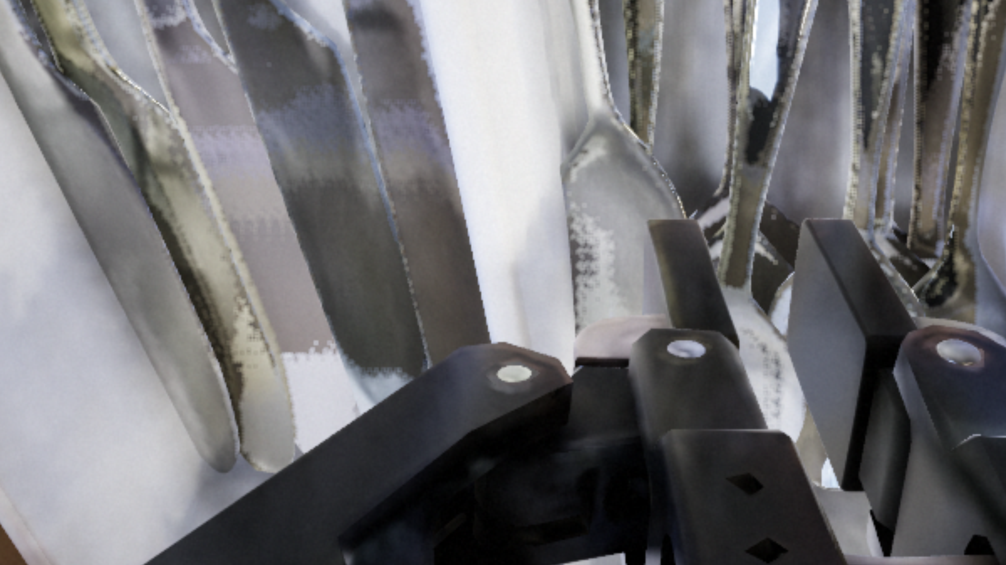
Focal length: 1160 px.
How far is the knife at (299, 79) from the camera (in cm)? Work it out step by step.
Physical size ≈ 1.8 cm
Edges: (246, 99), (345, 63)
Apparent size = √((345 - 246)² + (99 - 63)²) = 105 px
Depth = focal length · physical size / apparent size = 1160 · 1.8 / 105 = 19.9 cm
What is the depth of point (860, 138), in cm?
18.1
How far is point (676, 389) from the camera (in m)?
0.116
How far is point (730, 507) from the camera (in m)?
0.092
